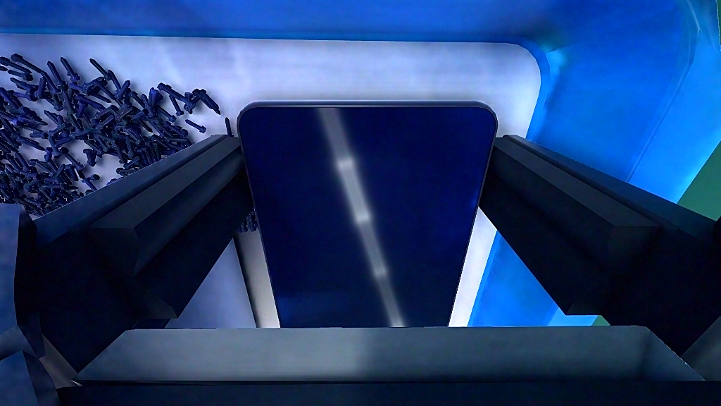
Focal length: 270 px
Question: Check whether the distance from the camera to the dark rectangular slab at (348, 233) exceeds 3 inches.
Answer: Yep

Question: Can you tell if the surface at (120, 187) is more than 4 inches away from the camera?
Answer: Nope

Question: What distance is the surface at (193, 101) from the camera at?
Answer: The depth is 3.5 inches.

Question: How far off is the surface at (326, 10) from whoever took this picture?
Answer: I'd estimate 2.6 inches.

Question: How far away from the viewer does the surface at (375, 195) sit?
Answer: Somewhere near 3.5 inches.

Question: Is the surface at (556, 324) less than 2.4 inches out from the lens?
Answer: Nope

